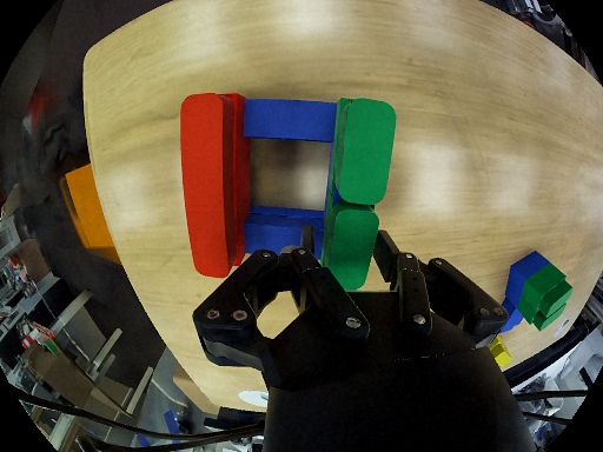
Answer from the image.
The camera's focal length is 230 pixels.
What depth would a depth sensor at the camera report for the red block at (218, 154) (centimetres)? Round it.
12 cm
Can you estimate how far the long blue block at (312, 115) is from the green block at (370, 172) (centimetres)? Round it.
6 cm
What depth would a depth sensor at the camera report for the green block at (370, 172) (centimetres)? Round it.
12 cm
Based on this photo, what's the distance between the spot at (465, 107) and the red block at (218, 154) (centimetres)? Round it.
23 cm
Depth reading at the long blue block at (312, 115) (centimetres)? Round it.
14 cm
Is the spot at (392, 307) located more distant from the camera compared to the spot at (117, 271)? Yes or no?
no
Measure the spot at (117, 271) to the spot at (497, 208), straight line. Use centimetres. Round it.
196 cm
